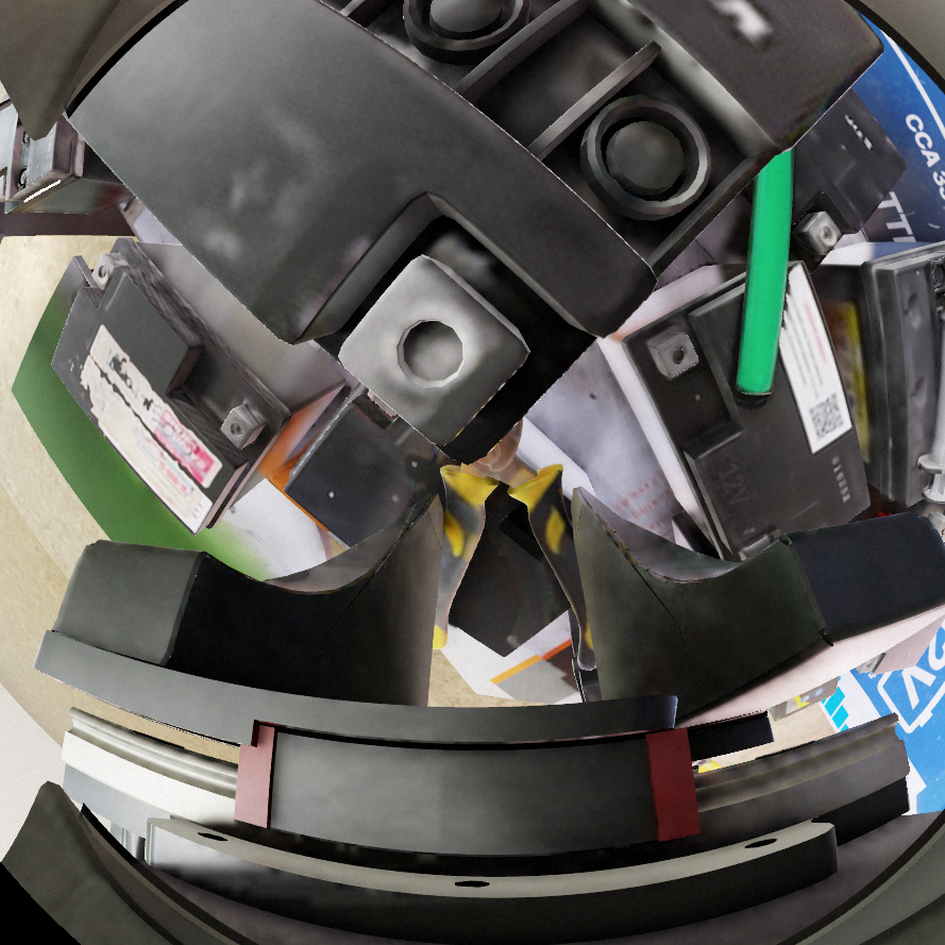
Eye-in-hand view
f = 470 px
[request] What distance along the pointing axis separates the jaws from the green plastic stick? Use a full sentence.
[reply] The axial distance from the jaws to the green plastic stick is 4.9 centimetres.
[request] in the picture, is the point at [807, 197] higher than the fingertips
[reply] Yes.
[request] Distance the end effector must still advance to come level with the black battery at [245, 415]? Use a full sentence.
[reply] Depth-wise, along the approach, the black battery at [245, 415] lies in front of the fingers by 2.4 centimetres.
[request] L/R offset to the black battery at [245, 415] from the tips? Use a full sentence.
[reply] Measured left/right from the fingertips, the black battery at [245, 415] sits 9.3 centimetres to the left.
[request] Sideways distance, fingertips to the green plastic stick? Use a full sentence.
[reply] Lining my fingers up with the green plastic stick takes a sideways move of 8.6 centimetres to the right.
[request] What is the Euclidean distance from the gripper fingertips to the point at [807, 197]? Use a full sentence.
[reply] The point at [807, 197] is located 14.1 centimetres from the end effector's fingertips.
